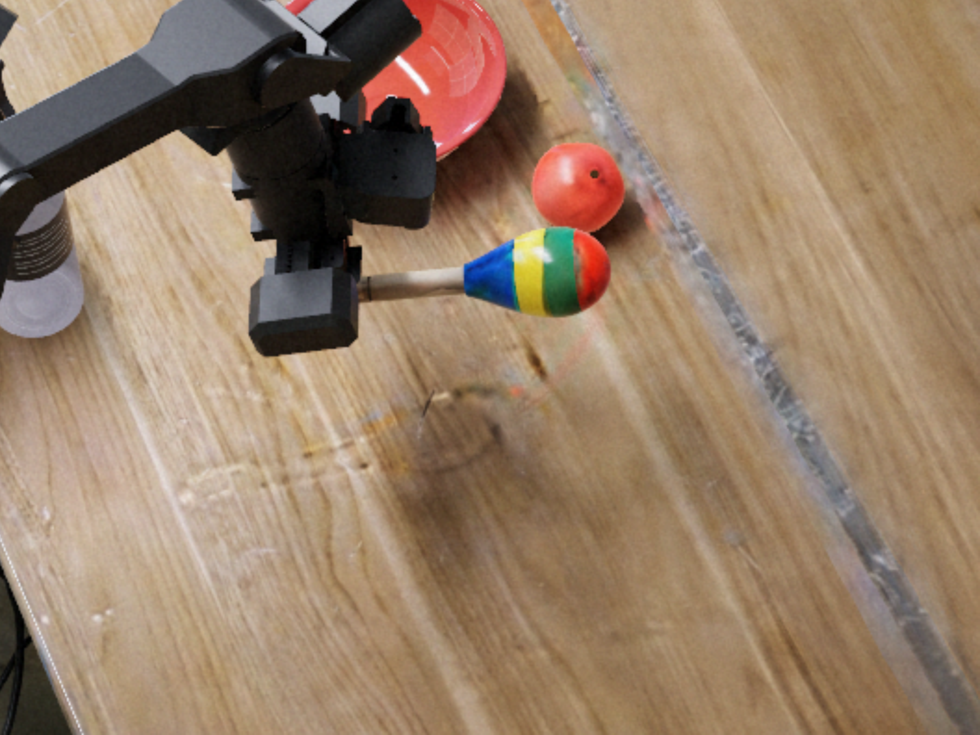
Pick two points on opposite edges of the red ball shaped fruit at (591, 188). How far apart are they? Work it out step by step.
Physical span ≈ 5.7 cm
Edge pixels: (534, 176), (623, 196)
Apparent span = √((623 − 534)² + (196 − 176)²) = 91 px
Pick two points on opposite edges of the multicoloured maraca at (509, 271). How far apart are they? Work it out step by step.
Physical span ≈ 12.3 cm
Edge pixels: (408, 271), (610, 271)
Apparent span = 610 − 408 = 202 px
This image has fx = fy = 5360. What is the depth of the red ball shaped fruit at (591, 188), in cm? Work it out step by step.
Depth = focal length × physical span ÷ apparent span = 5360 × 5.7 ÷ 91 = 335.7 cm
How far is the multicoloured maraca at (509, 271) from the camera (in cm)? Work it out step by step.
Depth = focal length × physical span ÷ apparent span = 5360 × 12.3 ÷ 202 = 326.4 cm
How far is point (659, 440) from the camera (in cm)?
329.6
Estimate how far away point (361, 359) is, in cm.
335.3
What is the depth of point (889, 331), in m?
3.330
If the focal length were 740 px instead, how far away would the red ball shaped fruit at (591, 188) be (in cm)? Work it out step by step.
Depth = focal length × physical span ÷ apparent span = 740 × 5.7 ÷ 91 = 46.4 cm
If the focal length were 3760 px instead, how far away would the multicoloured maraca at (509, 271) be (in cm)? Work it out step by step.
Depth = focal length × physical span ÷ apparent span = 3760 × 12.3 ÷ 202 = 229.0 cm
